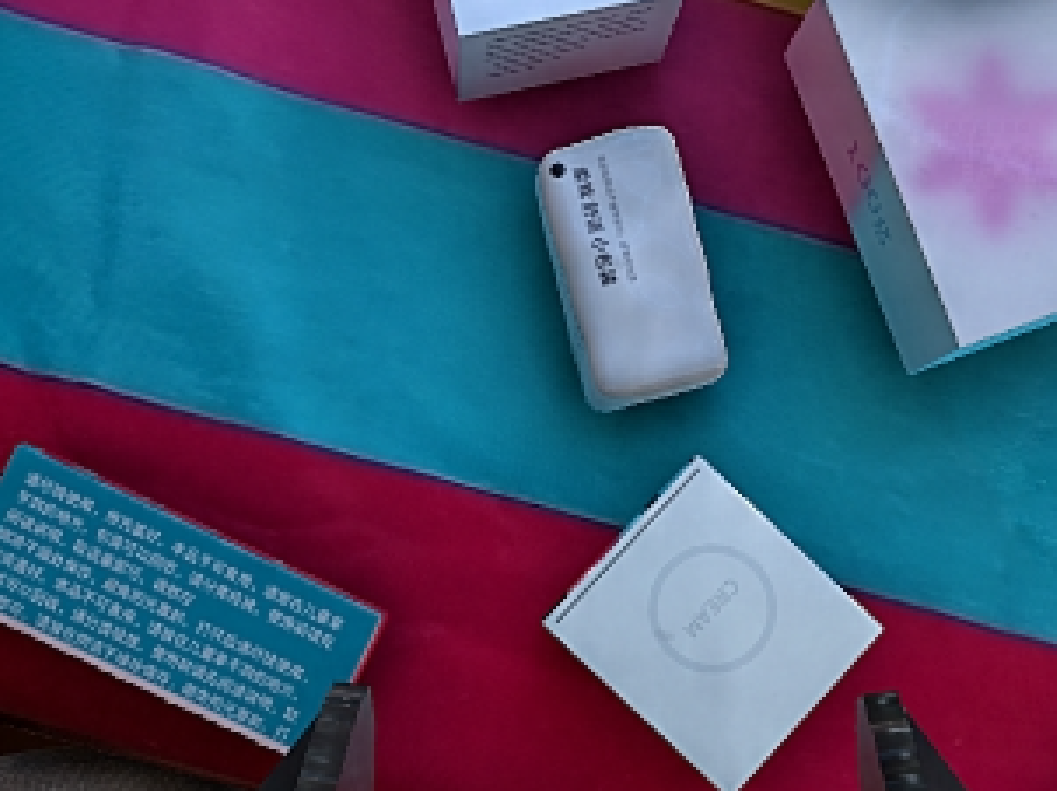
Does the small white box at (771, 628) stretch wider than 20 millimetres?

yep

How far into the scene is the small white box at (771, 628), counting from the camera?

282 millimetres

